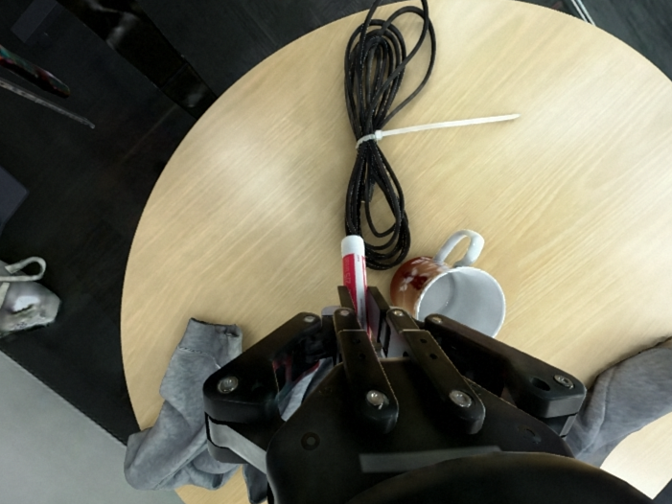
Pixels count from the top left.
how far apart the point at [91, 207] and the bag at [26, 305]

47.5 cm

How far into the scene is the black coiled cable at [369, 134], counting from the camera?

27.0 cm

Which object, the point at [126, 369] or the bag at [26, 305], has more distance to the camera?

The bag at [26, 305]

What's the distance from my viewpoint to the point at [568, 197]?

32.7 cm

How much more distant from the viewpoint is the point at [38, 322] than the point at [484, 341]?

84.7 cm

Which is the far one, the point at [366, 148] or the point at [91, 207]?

The point at [91, 207]

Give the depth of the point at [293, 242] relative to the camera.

31.0 cm

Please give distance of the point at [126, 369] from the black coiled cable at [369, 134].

44.4 cm

